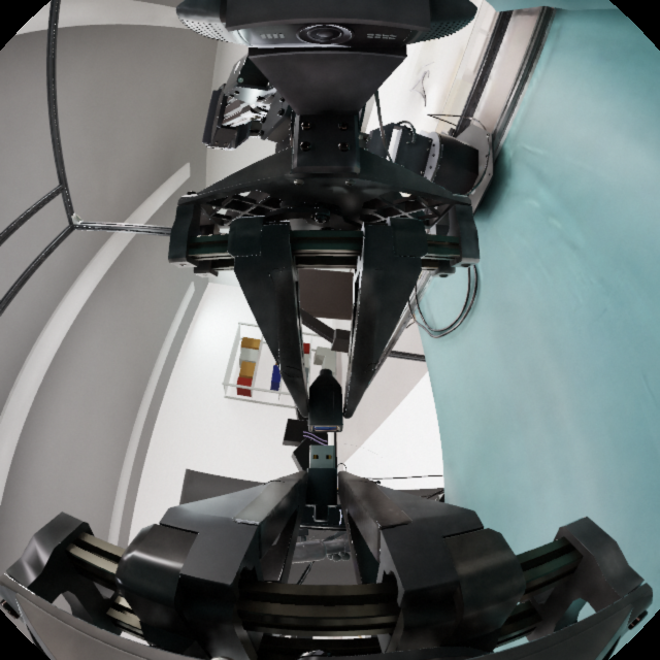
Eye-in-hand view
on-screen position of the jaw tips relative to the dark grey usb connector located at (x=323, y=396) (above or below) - below
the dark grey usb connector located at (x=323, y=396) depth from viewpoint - 15.1 cm
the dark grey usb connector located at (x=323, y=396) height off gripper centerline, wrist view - 3.2 cm up
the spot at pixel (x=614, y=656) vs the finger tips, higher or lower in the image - lower
